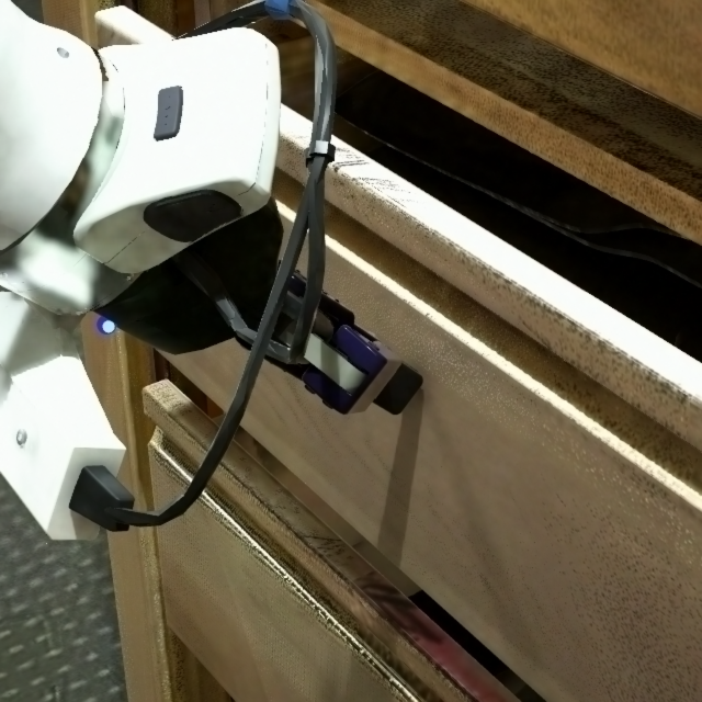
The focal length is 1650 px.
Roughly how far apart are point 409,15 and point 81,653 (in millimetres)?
896

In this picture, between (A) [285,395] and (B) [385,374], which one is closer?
(B) [385,374]

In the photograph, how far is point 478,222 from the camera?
3.016ft

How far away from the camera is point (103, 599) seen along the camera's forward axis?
1610 millimetres

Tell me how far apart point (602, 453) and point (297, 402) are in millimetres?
242

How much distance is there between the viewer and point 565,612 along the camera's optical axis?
694mm

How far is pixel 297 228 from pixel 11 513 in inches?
50.74

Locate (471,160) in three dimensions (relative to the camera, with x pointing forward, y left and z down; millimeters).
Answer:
(898, -65, -104)

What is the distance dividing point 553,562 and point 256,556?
31.7 centimetres

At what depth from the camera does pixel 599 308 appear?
0.630 metres

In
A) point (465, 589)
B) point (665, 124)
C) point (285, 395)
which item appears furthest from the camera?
point (285, 395)

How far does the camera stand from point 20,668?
153.0 centimetres

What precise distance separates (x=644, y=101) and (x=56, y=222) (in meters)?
0.302

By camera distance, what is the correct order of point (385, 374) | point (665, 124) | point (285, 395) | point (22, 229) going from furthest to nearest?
point (285, 395) → point (665, 124) → point (385, 374) → point (22, 229)

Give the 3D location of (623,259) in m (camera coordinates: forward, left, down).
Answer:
(0.871, -0.144, -0.048)

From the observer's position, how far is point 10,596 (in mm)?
1617

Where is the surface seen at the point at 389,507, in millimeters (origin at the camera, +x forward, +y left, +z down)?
(795, -19, 75)

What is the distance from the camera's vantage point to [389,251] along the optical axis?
2.408ft

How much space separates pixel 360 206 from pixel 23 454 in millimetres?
214

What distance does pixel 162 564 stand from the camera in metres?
1.112

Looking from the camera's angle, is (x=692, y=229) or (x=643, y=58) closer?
(x=643, y=58)

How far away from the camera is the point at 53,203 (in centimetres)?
54.3
